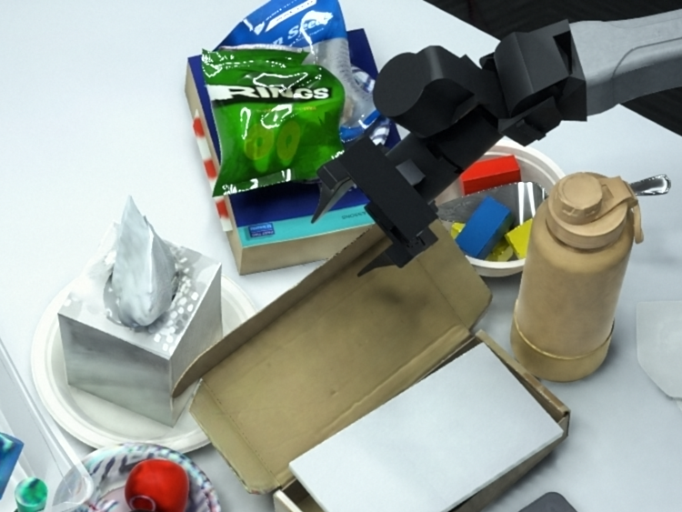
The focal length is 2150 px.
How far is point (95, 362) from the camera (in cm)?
197.8
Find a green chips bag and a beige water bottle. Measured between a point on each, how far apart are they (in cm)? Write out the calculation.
Green chips bag: at (271, 145), depth ≈ 205.0 cm
Beige water bottle: at (558, 310), depth ≈ 194.4 cm
Offset across the image ≈ 30.6 cm
Depth offset = 205.0 - 194.4 = 10.6 cm
Total distance = √(offset across the image² + depth offset²) = √(30.6² + 10.6²) = 32.4 cm
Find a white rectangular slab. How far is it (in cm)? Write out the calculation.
Location: (444, 448)
Edge pixels: (392, 399), (461, 502)
Apparent size = √((461 - 392)² + (502 - 399)²) = 124 px
True size ≈ 11.8 cm
Depth = focal length · true size / apparent size = 2150 · 11.8 / 124 = 204.6 cm
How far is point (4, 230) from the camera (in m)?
2.139
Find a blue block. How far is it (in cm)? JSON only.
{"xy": [472, 235], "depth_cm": 206.6}
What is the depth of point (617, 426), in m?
2.027
